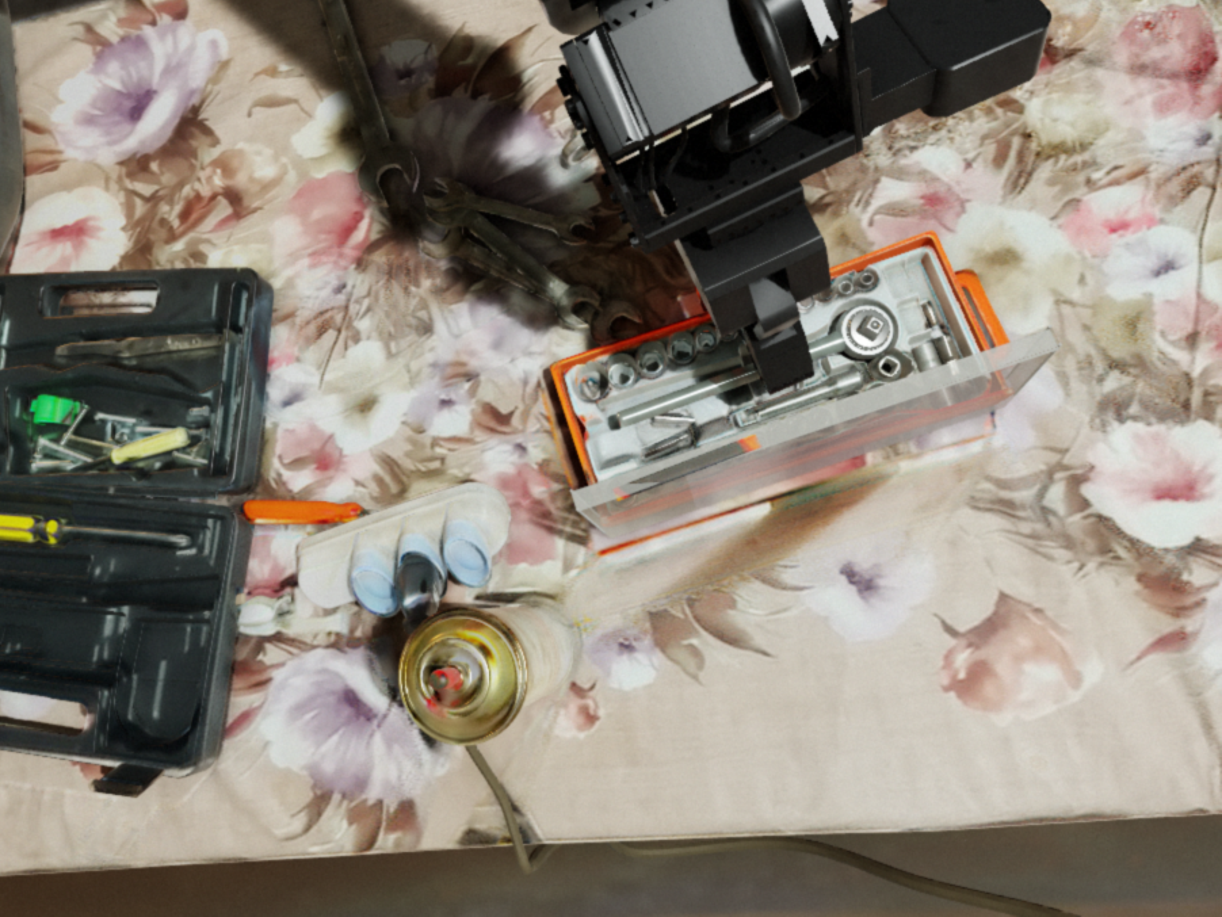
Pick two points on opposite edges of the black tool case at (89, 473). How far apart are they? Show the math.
Real span ≈ 32.8 cm
Opposite edges: (42, 757), (123, 269)
Span in pixels = √((123 - 42)² + (757 - 269)²) = 495 px
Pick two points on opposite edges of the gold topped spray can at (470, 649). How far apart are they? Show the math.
Real span ≈ 5.7 cm
Opposite edges: (441, 611), (520, 712)
Span in pixels = √((520 - 441)² + (712 - 611)²) = 128 px
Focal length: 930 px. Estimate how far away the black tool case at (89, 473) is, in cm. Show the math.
Distance = focal length · real span / span in pixels = 930 · 32.8 / 495 = 61.6 cm
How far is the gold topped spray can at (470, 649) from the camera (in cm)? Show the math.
Distance = focal length · real span / span in pixels = 930 · 5.7 / 128 = 41.4 cm
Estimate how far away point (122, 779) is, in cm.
55.0
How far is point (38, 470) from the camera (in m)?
0.645
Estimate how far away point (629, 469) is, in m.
0.558
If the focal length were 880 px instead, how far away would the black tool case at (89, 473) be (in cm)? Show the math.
Distance = focal length · real span / span in pixels = 880 · 32.8 / 495 = 58.3 cm
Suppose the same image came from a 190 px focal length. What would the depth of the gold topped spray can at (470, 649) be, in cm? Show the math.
Distance = focal length · real span / span in pixels = 190 · 5.7 / 128 = 8.5 cm
